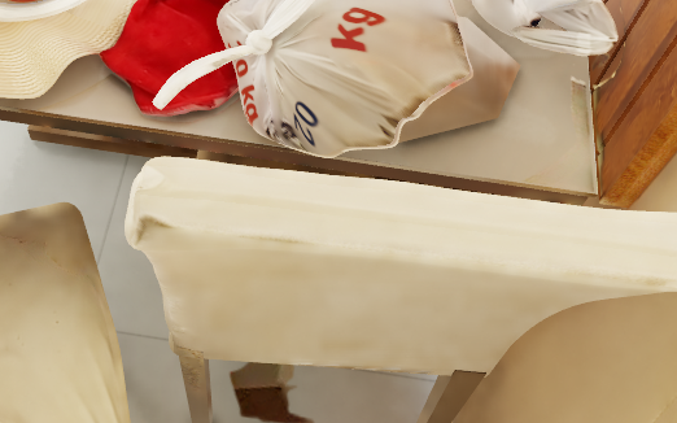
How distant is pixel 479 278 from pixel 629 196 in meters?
0.199

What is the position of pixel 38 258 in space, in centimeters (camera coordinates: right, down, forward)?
(-39.1, 6.2, 106.9)

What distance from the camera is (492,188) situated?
2.733 ft

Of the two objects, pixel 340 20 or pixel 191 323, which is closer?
pixel 340 20

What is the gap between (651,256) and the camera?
0.565 meters

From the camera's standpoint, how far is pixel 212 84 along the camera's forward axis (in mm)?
814

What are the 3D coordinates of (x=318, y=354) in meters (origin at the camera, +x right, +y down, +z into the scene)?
(-0.027, 0.186, 1.097)

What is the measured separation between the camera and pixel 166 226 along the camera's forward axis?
0.539 metres

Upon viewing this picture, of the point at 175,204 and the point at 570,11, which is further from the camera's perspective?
the point at 570,11

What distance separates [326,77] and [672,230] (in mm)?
287

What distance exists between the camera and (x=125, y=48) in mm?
816

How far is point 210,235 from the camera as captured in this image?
1.796 feet

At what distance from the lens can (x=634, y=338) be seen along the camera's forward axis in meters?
0.770

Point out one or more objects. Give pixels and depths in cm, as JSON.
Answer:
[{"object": "covered chair", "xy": [385, 279], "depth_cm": 78.4}, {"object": "tied white plastic bag", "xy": [396, 61], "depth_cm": 69.3}]

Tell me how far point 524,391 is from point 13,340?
635 millimetres

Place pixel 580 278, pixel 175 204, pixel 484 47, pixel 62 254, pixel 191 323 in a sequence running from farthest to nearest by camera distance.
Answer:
pixel 62 254 > pixel 191 323 > pixel 484 47 > pixel 580 278 > pixel 175 204

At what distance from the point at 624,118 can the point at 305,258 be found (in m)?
0.332

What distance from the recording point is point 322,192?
1.807 feet
